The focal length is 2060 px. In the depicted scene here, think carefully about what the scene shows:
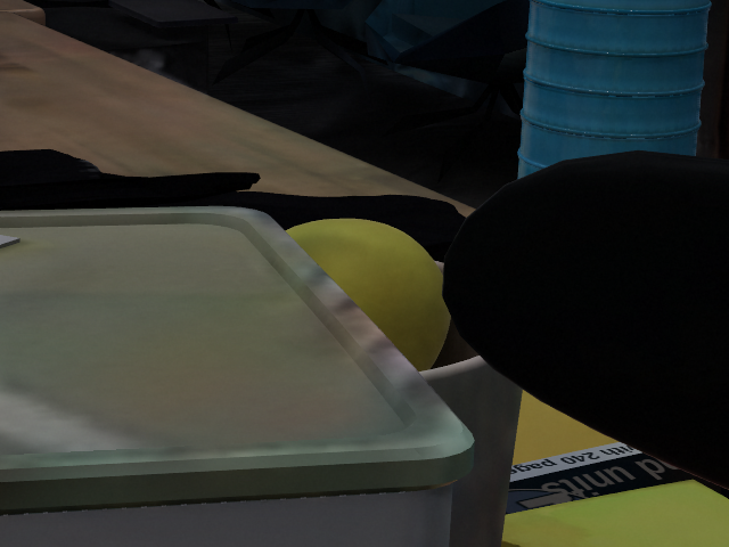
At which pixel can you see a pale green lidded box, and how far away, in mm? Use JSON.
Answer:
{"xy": [180, 403], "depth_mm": 236}

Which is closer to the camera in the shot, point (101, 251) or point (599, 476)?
point (101, 251)

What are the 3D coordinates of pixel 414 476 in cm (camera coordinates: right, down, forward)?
(0.5, 2.2, 22.0)

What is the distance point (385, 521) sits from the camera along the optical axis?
0.222m

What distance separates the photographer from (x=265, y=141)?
1096mm

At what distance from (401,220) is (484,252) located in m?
0.634

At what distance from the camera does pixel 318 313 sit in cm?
27.2

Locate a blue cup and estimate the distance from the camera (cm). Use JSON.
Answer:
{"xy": [607, 39], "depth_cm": 79.3}

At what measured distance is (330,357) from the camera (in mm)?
255

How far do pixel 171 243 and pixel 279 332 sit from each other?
0.153 ft

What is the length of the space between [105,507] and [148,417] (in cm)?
2.0

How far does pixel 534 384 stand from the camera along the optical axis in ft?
0.899

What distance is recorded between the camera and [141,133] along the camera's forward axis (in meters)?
1.105

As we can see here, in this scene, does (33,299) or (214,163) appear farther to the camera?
(214,163)

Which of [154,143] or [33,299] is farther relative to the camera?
[154,143]

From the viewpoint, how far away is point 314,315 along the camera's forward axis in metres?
0.273

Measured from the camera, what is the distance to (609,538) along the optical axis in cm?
50.4

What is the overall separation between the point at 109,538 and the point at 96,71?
108.2cm

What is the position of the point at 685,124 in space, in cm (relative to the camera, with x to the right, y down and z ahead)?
(12.7, -5.9, 81.4)
